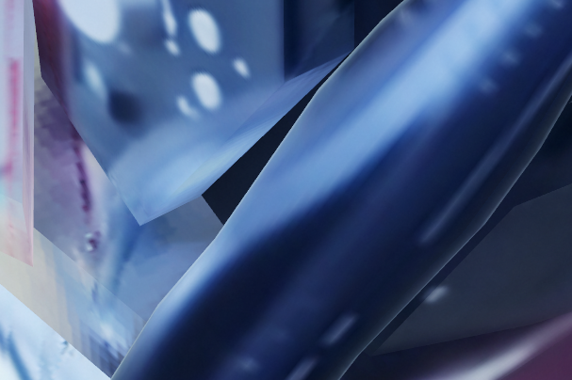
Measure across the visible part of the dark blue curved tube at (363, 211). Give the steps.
Physical span ≈ 3.3 cm
Endpoints: (283, 140), (434, 275)
Span in pixels = √((434 - 283)² + (275 - 140)²) = 203 px
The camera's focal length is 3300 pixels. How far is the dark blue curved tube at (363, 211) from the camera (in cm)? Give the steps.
Depth = focal length × physical span / span in pixels = 3300 × 3.3 / 203 = 53.6 cm
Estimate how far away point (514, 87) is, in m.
0.517
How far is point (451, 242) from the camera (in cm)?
53.2
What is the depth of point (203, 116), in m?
0.617
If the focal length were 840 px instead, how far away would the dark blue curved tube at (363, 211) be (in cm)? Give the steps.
Depth = focal length × physical span / span in pixels = 840 × 3.3 / 203 = 13.7 cm
